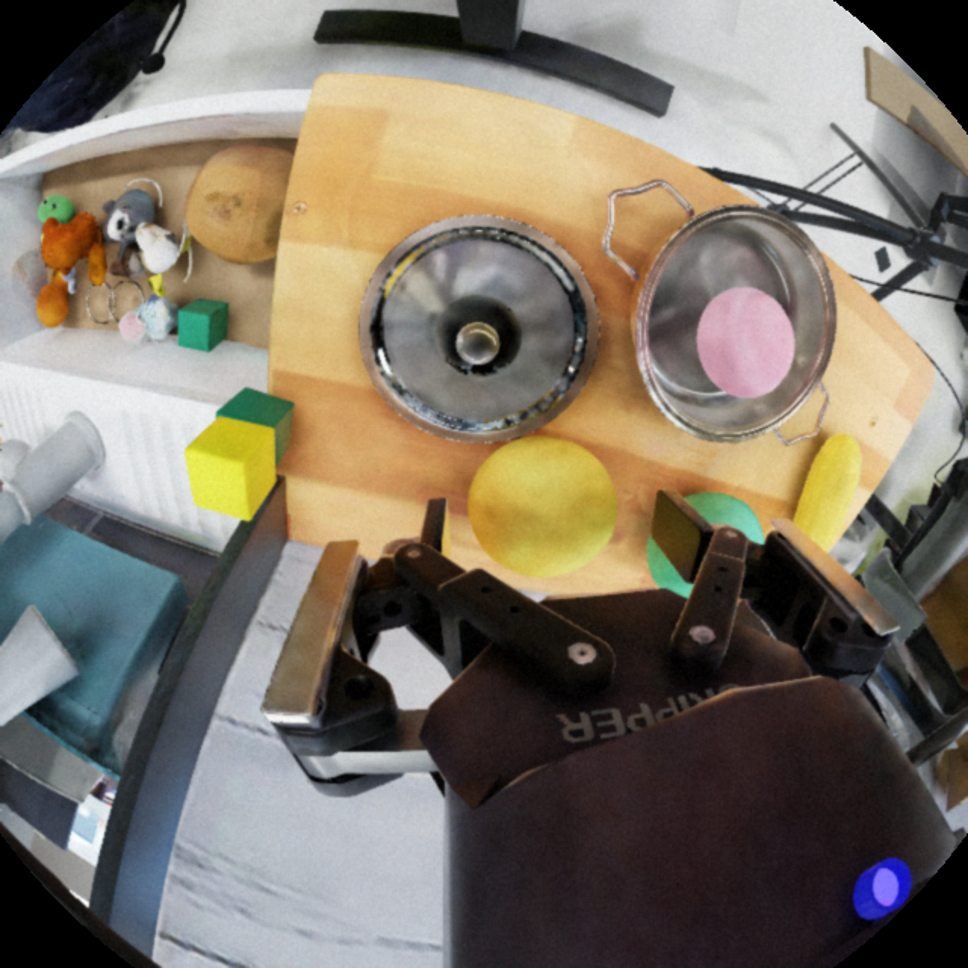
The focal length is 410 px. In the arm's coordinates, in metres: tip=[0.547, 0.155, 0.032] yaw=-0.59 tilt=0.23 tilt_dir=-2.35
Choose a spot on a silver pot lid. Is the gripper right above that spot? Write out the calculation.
Silver pot lid: at (465, 365)
Spot straight below the gripper: (542, 456)
Gap right in the picture ≈ -0.035 m
Gap up in the picture ≈ 0.047 m
Picture right, in the arm's axes = (cos(yaw), sin(yaw)) = (cos(-0.59), sin(-0.59)) = (0.831, -0.556)
Picture up, in the arm's axes = (-sin(yaw), cos(yaw)) = (0.556, 0.831)
Move = gap right × picture right + gap up × picture up = -0.035 × (0.831, -0.556) + 0.047 × (0.556, 0.831) = (-0.003, 0.059) m
Target = tip + move = (0.547, 0.155) + (-0.003, 0.059) = (0.544, 0.214) m
Distance to move = √((-0.003)² + 0.059²) = 0.059 m
Lined up (within 0.02 m)? 0.059 ≥ 0.02, so no
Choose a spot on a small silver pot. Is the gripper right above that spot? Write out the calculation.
Small silver pot: at (691, 273)
Spot straight below the gripper: (542, 456)
Gap right in the picture ≈ 0.061 m
Gap up in the picture ≈ 0.092 m
Picture right, in the arm's axes = (cos(yaw), sin(yaw)) = (cos(-0.59), sin(-0.59)) = (0.831, -0.556)
Picture up, in the arm's axes = (-sin(yaw), cos(yaw)) = (0.556, 0.831)
Move = gap right × picture right + gap up × picture up = 0.061 × (0.831, -0.556) + 0.092 × (0.556, 0.831) = (0.102, 0.043) m
Target = tip + move = (0.547, 0.155) + (0.102, 0.043) = (0.649, 0.198) m
Distance to move = √(0.102² + 0.043²) = 0.111 m
Lined up (within 0.02 m)? 0.111 ≥ 0.02, so no
